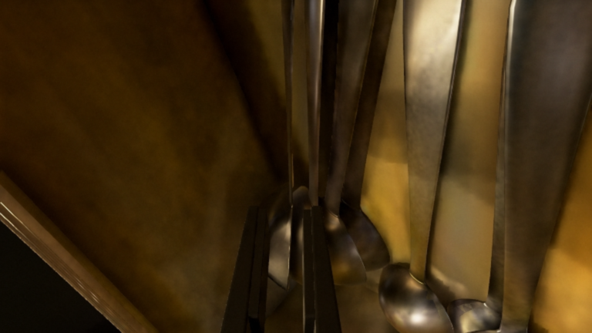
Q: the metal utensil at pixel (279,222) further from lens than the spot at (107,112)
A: yes
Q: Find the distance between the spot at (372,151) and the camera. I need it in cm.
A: 16.1 cm
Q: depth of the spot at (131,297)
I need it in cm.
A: 18.2 cm
